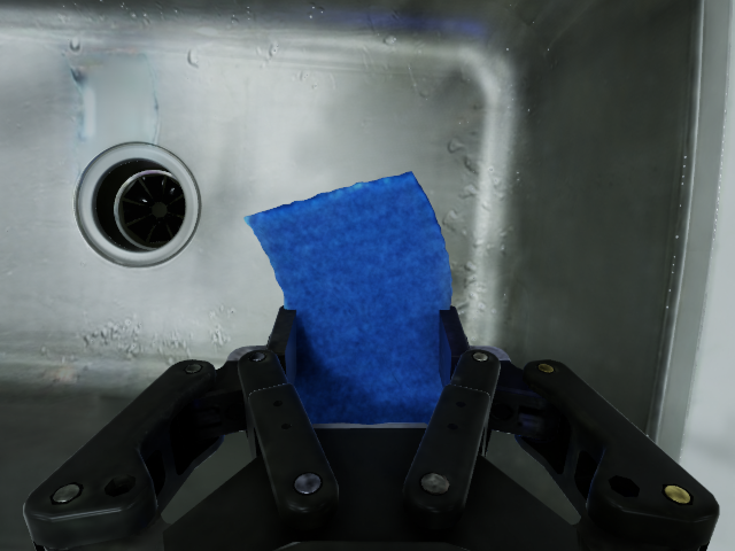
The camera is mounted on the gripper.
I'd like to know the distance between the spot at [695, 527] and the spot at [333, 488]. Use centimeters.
7.0 cm
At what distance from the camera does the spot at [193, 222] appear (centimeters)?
47.2 cm
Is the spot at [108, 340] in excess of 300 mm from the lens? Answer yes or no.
Yes
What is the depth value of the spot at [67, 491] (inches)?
3.9 in
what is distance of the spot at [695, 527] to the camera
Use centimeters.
9.4 cm
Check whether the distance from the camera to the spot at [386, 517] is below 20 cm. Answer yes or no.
Yes
